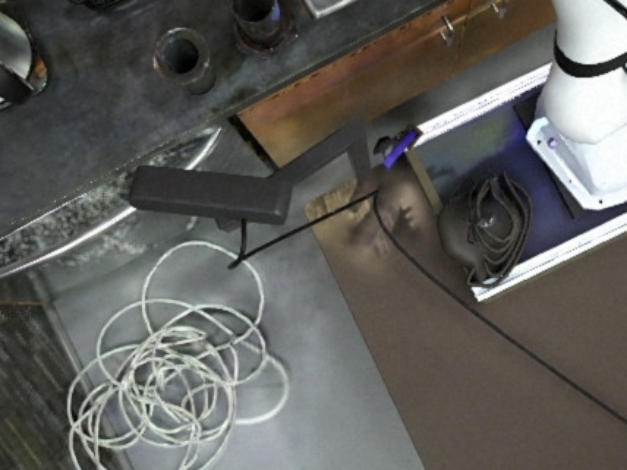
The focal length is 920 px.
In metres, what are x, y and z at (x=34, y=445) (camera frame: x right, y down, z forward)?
(-0.686, 0.519, 2.288)

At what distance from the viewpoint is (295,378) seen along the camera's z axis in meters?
2.25

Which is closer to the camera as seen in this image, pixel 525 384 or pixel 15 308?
pixel 525 384

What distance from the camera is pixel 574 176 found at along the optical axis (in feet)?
4.70

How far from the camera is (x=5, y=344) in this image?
7.592ft

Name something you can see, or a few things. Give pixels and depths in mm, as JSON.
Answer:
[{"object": "dishwasher door", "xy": [62, 236], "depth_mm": 1640}, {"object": "cabinet door", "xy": [409, 72], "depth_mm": 1895}]

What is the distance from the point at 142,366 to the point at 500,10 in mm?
1219

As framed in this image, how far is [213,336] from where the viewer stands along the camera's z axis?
89.47 inches

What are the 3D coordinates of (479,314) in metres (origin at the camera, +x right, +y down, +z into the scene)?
(0.269, 0.128, 1.491)

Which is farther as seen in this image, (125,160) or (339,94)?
(339,94)

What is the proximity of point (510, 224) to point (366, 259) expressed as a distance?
239mm

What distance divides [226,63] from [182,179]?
49.5 centimetres

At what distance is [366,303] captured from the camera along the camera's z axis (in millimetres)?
1508

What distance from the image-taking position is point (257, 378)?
225.5 cm

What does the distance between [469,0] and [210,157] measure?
0.53 metres

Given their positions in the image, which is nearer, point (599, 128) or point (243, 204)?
point (243, 204)

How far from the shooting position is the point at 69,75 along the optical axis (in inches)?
57.26

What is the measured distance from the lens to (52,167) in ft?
4.74
